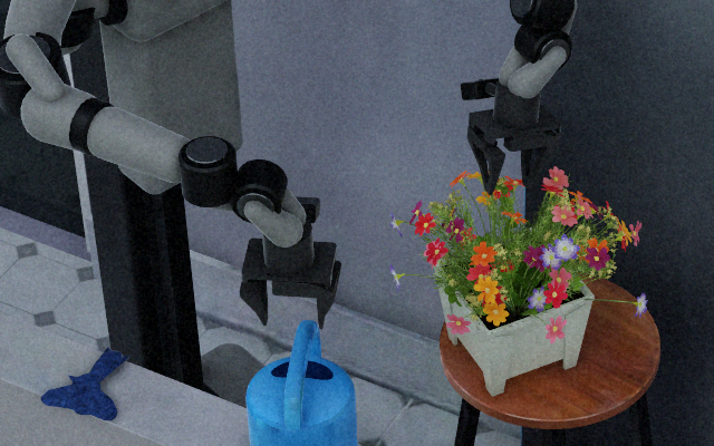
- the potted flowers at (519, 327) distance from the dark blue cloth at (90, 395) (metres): 0.56
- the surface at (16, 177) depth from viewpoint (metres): 4.69
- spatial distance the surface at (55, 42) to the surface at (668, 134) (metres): 0.91
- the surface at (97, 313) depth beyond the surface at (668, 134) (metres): 1.13
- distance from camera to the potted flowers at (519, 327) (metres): 3.27
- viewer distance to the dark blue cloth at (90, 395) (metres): 3.21
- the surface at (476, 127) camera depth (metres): 3.15
